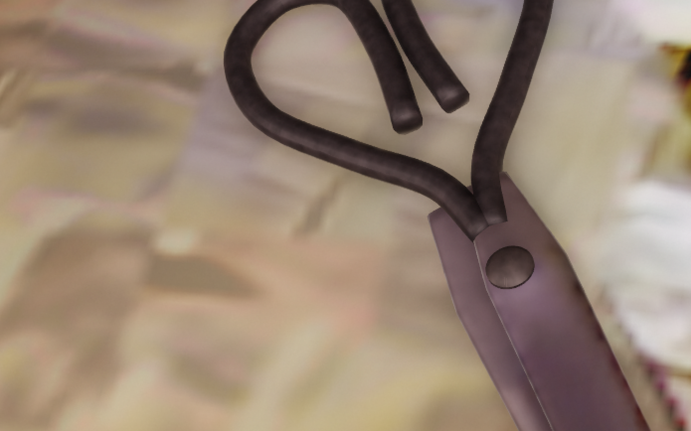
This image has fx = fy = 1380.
From the camera's viewpoint, the closer of the dark scissors seen at (512, 294) and the point at (218, 36) is the dark scissors seen at (512, 294).
In this image, the point at (250, 146) is behind the point at (635, 331) by roughly 49 mm.
The z-distance from the camera to the point at (662, 428) is 218 mm.
